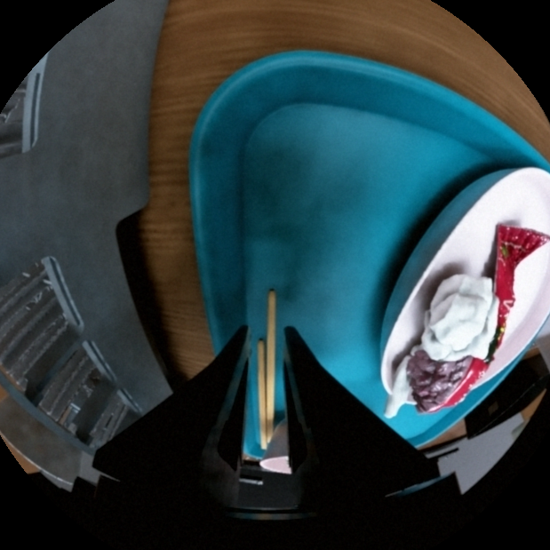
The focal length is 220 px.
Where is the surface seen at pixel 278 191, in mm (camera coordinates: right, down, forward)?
(2, -35, 86)

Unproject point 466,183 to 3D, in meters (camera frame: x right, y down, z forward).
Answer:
(0.095, -0.045, 0.072)

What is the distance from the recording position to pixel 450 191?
76mm

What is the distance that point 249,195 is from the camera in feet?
0.29

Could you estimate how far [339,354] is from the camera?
0.13m

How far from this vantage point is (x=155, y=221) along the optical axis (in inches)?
3.91

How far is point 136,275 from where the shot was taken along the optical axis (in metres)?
0.12

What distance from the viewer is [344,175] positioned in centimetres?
8.0

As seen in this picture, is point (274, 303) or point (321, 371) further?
point (274, 303)

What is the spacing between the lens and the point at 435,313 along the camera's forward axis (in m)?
0.08

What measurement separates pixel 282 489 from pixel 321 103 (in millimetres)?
1781

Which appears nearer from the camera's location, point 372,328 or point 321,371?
point 321,371

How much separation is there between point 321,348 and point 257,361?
4.4 centimetres

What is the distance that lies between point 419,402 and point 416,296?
0.07 m

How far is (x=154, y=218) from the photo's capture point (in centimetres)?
9.8

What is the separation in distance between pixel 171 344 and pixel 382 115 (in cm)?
18.8
